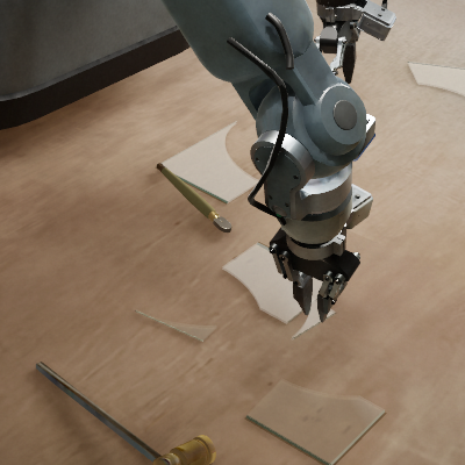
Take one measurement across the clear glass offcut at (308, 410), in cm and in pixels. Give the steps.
Physical span ≈ 10.8 cm
Opposite edges: (272, 389), (359, 440)
Apparent span = √((359 − 272)² + (440 − 389)²) = 101 px
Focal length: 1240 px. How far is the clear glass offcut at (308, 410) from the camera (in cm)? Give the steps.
Distance = focal length × physical span ÷ apparent span = 1240 × 10.8 ÷ 101 = 132.6 cm
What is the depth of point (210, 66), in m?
1.082
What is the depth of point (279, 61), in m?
1.044
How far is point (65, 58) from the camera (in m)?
1.546
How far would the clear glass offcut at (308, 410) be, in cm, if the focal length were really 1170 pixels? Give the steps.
Distance = focal length × physical span ÷ apparent span = 1170 × 10.8 ÷ 101 = 125.1 cm
